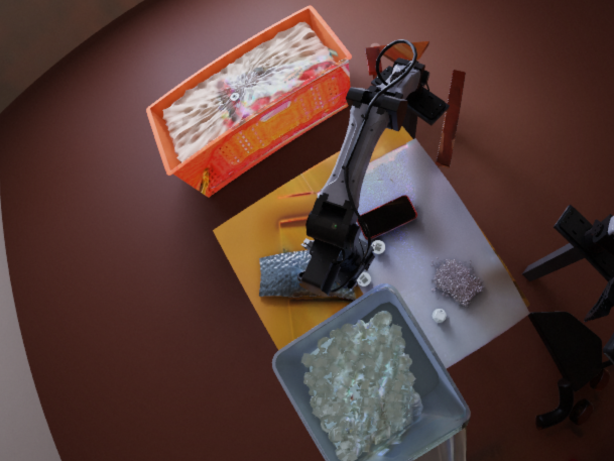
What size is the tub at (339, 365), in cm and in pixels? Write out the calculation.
Physical size ≈ 30.0 cm
Opposite edges: (305, 426), (434, 349)
Apparent size = √((434 − 305)² + (426 − 349)²) = 150 px
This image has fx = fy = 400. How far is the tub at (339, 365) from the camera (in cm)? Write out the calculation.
Distance from the camera = focal length × physical size / apparent size = 400 × 30.0 / 150 = 80.0 cm
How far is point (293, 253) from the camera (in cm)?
94.2
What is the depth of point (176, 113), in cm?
134.3
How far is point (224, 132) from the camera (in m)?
1.248
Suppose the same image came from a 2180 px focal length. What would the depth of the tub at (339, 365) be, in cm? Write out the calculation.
Distance from the camera = focal length × physical size / apparent size = 2180 × 30.0 / 150 = 436.0 cm
